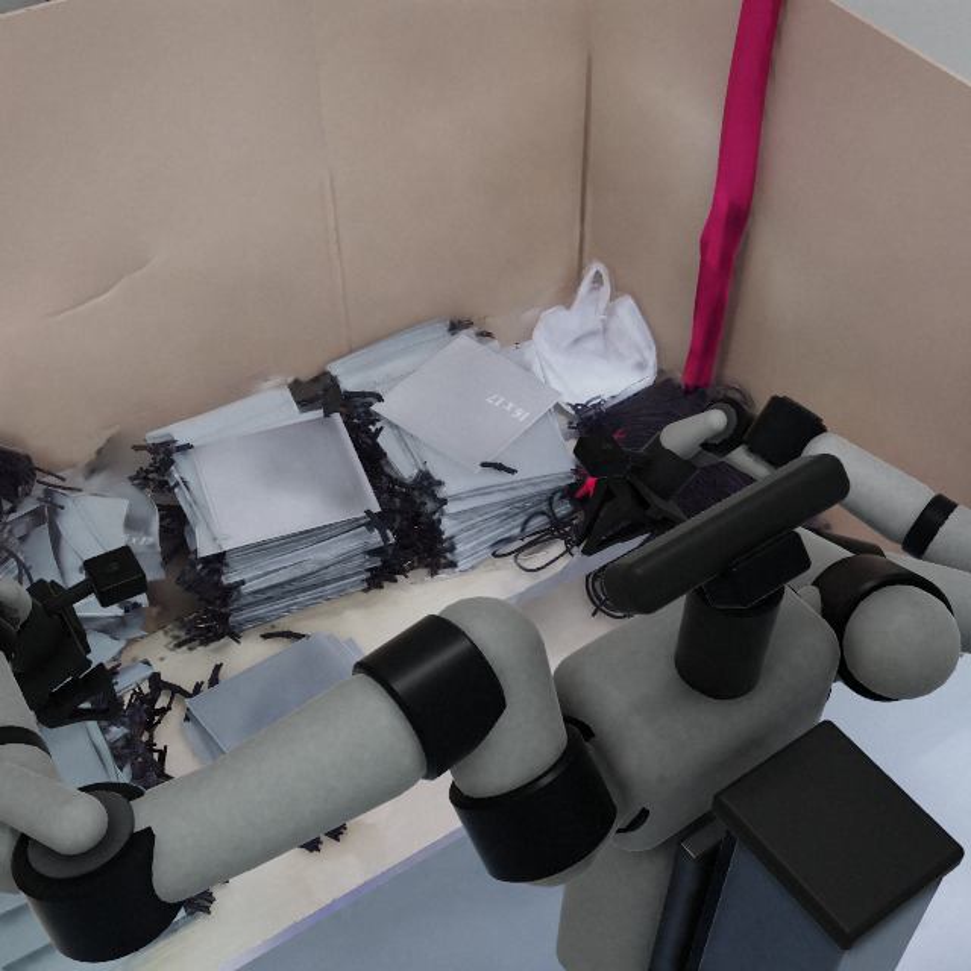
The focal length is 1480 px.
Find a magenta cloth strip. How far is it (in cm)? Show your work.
Location: (738, 169)
Edge pixels: (713, 194), (752, 201)
Size in pixels = sqrt((752 - 713)^2 + (201 - 194)^2) = 40 px
True size ≈ 4.3 cm
Distance from the camera = focal length * true size / size in pixels = 1480 * 4.3 / 40 = 159.1 cm
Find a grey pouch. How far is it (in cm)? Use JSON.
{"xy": [487, 413], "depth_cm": 174.8}
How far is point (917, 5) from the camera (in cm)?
218.7
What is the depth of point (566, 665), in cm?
101.0
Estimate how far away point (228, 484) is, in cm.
158.9
